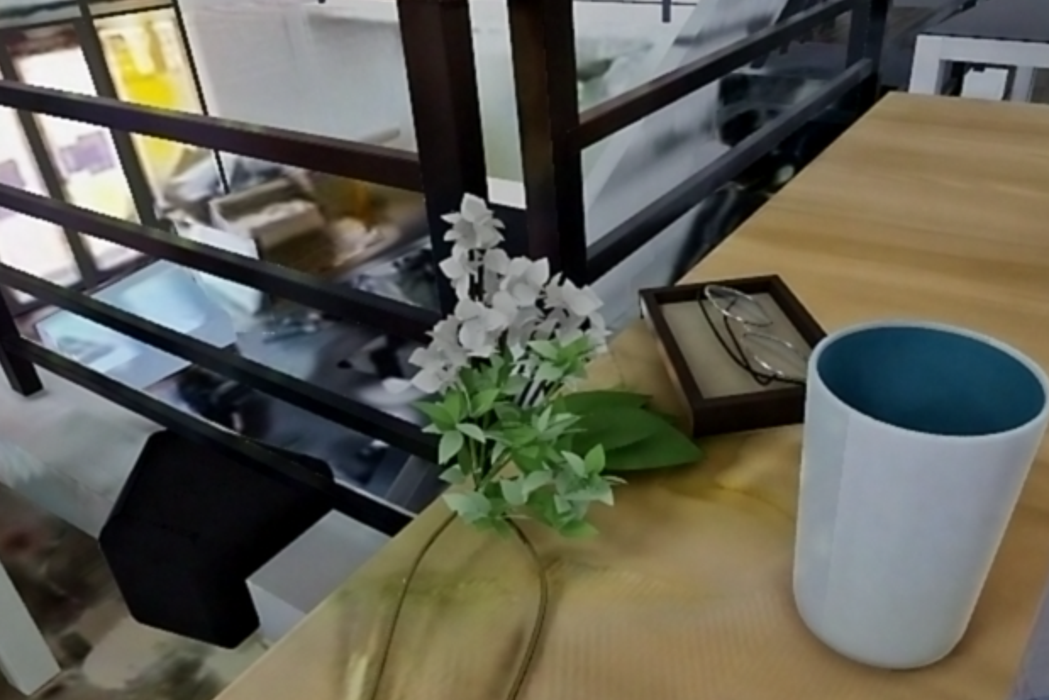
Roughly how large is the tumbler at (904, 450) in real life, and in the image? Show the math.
Real size ≈ 13.4 cm
Opposite edges: (827, 645), (954, 327)
Size in pixels = √((954 - 827)² + (645 - 327)²) = 342 px
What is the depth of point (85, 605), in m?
1.320
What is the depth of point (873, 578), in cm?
28.6
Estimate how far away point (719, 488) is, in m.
0.405
